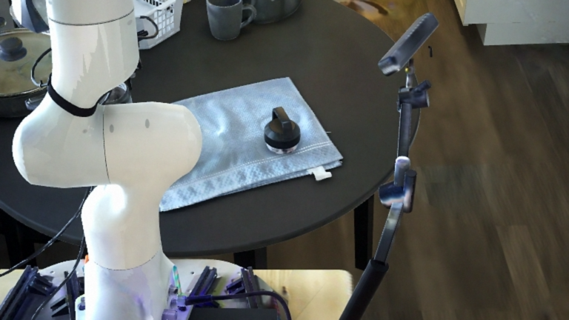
Input: distance from camera to the black lid located at (279, 137) in feet? Tell me briefly.
Output: Approximately 6.7 ft.
Input: Depth-wise, which is further back, the spot at (476, 167) or the spot at (235, 61)? Tell me briefly.
Output: I think the spot at (476, 167).
Input: Looking at this photo, what's the depth of the spot at (138, 206) in feet? Tell me briefly.
Output: Approximately 4.4 ft.
Input: Quick one: depth of the gray mug located at (229, 18) in feet? Tell me briefly.
Output: Somewhere near 7.8 ft.
Input: Give the 3D distance separating the black lid located at (279, 137) and the gray mug located at (229, 18). (Unit: feet) Tell me briefly.
Output: Around 1.5 ft, point to point.
Input: Camera distance of the spot at (432, 304) in feet? Tell me briefly.
Output: Roughly 9.0 ft from the viewpoint.
Input: Is the spot at (557, 143) in excess of 30 ft from the lens? Write 1 for yes and 0 for no.
Output: 0
Input: Estimate how far from the lens the spot at (524, 126) is. (Unit: feet) Tell me briefly.
Output: The camera is 11.1 ft from the spot at (524, 126).
